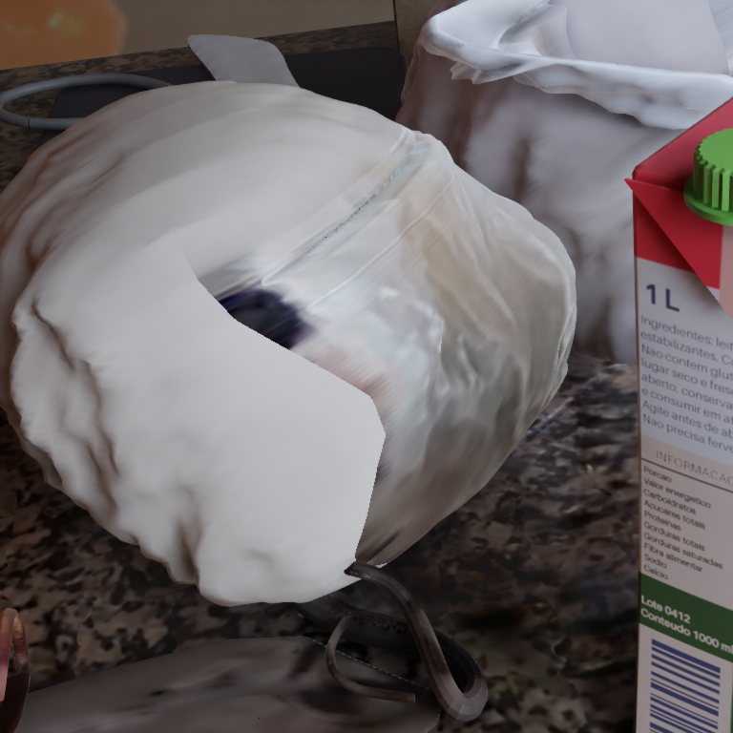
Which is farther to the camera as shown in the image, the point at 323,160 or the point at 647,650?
the point at 323,160

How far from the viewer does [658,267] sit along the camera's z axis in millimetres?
428

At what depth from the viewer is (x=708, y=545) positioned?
46.3 cm

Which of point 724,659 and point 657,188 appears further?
point 724,659

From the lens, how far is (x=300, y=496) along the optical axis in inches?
21.12

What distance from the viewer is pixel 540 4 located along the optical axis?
681 millimetres

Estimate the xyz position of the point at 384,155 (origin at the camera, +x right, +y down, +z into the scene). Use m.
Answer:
(0.006, -0.074, 0.559)

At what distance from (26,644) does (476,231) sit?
212 millimetres

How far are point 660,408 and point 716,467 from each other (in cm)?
2.2

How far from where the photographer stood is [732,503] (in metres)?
0.45

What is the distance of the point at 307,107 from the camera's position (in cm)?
57.5

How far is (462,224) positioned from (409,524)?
107mm

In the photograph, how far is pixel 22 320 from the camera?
0.55 m

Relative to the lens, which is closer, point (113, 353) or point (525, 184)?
point (113, 353)

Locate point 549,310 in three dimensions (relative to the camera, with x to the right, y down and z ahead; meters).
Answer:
(0.067, -0.021, 0.591)

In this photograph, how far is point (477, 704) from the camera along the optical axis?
21.10 inches

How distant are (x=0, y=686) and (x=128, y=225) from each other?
16.0cm
